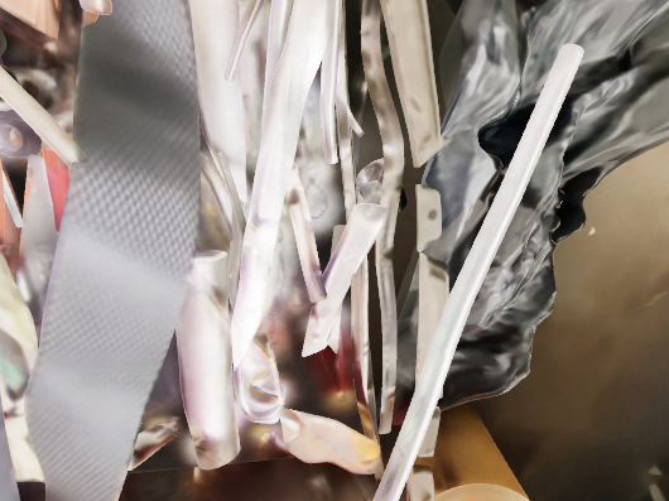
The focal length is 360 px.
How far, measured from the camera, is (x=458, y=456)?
0.678ft

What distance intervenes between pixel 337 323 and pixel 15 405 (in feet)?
0.456

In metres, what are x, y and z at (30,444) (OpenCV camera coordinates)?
(-0.123, 0.082, 0.161)

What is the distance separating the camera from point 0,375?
16.0cm

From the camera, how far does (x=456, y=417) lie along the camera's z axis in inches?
9.68

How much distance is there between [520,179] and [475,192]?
113 millimetres

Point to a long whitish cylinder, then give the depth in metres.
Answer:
(216, 415), 0.182 metres

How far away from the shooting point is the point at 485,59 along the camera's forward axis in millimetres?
143

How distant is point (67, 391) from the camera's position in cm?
15.1

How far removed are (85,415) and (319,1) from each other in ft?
0.596

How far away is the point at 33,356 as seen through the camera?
156mm

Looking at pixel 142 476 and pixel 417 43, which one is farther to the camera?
pixel 142 476

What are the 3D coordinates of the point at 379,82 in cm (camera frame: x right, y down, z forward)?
(2.1, -6.7, 15.4)

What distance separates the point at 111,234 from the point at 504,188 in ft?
0.391

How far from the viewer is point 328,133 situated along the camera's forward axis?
0.163 meters

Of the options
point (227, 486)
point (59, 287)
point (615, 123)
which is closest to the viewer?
point (59, 287)

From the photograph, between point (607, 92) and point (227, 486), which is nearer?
point (607, 92)

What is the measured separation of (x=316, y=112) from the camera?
185 mm

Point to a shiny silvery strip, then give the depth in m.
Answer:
[293, 99], 0.145 m
